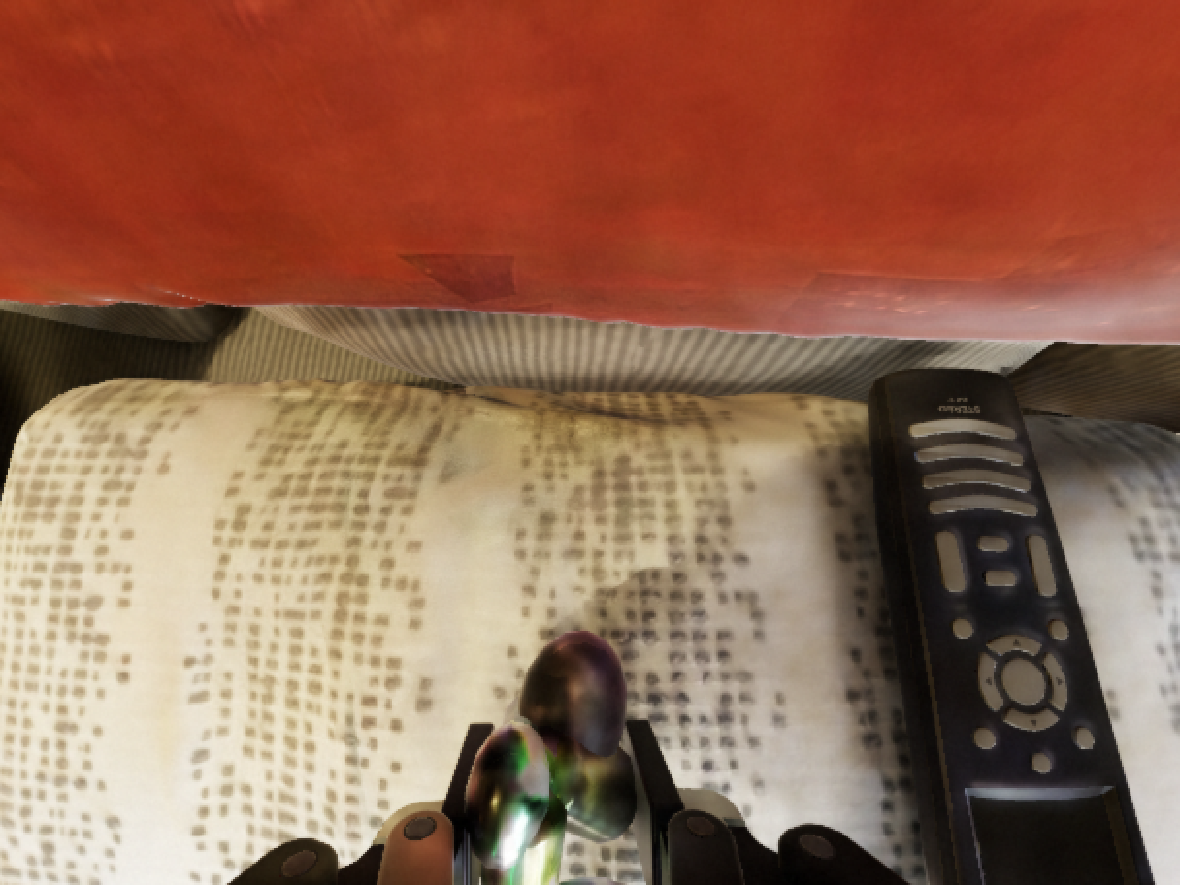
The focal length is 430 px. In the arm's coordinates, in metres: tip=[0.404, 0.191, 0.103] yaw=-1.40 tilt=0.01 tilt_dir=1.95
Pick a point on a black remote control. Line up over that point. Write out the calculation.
Black remote control: at (1068, 851)
Spot straight below the gripper: (561, 722)
Gap right in the image ≈ 0.147 m
Gap up in the image ≈ -0.029 m
Image right, in the arm's axes = (cos(yaw), sin(yaw)) = (cos(-1.40), sin(-1.40)) = (0.170, -0.985)
Image up, in the arm's axes = (-sin(yaw), cos(yaw)) = (0.985, 0.170)
Move = gap right × image right + gap up × image up = 0.147 × (0.170, -0.985) + (-0.029) × (0.985, 0.170) = (-0.004, -0.150) m
Target = tip + move = (0.404, 0.191) + (-0.004, -0.150) = (0.400, 0.041) m
Distance to move = √((-0.004)² + (-0.150)²) = 0.150 m
Lined up to begin with (within 0.02 m)? 0.150 ≥ 0.02, so no
